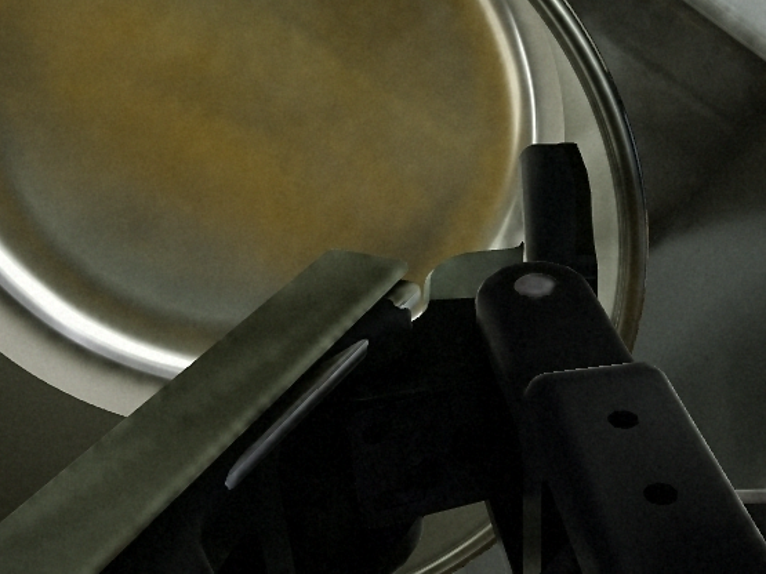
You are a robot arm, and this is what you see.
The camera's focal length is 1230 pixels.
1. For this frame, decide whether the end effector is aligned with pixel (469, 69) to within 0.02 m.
No
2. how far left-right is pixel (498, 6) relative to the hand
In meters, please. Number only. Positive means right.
-0.026
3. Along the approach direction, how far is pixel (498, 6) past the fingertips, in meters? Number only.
0.055
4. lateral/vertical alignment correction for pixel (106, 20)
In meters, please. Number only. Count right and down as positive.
[-0.095, -0.009]
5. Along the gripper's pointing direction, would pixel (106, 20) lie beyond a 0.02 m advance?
Yes
